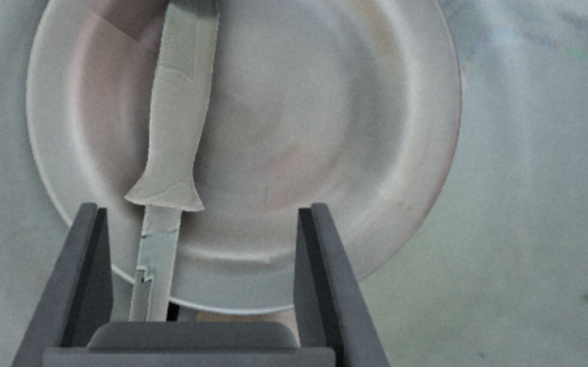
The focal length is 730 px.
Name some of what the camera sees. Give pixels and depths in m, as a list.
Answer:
- knife (183,42): 0.363 m

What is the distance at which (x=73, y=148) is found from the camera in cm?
35.8

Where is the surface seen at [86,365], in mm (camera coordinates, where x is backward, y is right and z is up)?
(-66, -19, -17)

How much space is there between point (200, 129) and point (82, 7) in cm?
8.6

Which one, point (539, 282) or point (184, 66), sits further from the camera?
point (539, 282)

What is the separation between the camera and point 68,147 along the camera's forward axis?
1.171 ft

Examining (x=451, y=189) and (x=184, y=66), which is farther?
(x=451, y=189)

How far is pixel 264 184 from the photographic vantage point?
1.277 feet

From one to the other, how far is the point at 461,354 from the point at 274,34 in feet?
0.72

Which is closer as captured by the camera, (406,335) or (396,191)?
(396,191)

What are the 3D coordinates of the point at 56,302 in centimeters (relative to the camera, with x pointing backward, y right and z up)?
(-13.9, -4.6, -2.3)

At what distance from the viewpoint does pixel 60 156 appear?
355mm

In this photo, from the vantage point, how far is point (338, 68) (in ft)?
1.29

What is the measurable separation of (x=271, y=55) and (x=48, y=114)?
4.79 inches

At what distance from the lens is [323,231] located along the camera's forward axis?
16.9 centimetres

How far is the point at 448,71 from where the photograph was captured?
0.37 metres

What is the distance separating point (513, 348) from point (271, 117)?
0.643 feet

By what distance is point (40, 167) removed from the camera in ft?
1.16
